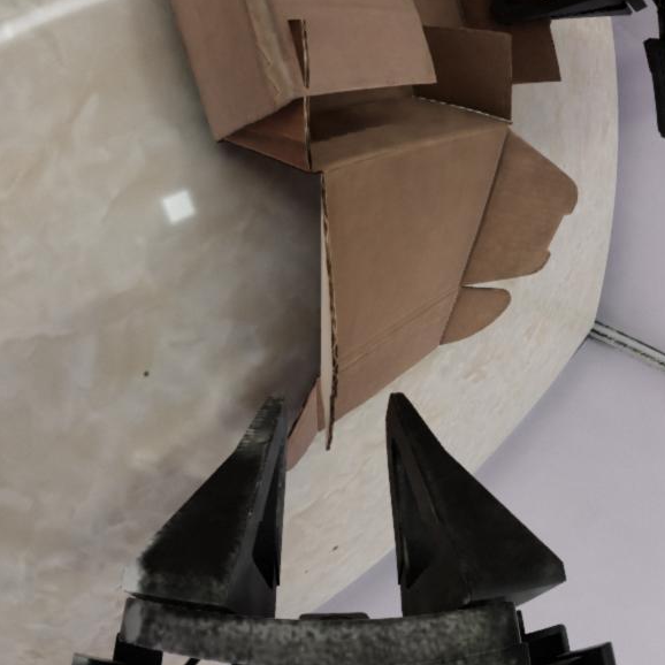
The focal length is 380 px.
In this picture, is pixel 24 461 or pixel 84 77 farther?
pixel 24 461

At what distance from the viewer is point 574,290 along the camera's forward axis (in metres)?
0.470

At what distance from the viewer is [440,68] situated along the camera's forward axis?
142 mm

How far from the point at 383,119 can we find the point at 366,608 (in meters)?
0.513

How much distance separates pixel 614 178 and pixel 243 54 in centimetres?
64.4

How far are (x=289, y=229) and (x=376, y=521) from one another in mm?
306

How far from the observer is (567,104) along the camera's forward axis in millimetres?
290

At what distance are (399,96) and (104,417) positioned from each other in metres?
0.210

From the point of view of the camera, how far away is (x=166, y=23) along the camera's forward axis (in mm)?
100

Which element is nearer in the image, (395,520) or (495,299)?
(395,520)

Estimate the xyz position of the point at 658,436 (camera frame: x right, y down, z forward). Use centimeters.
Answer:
(56.0, 17.2, 45.9)

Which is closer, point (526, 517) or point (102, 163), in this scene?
point (102, 163)

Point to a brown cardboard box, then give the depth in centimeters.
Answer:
(453, 168), 13.0 centimeters

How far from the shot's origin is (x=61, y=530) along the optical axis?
0.147 meters

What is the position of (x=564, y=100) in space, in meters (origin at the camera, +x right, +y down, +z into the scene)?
(0.235, -0.238, 0.284)

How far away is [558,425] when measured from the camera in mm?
548

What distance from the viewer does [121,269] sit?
13.1cm

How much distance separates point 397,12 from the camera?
3.39 inches
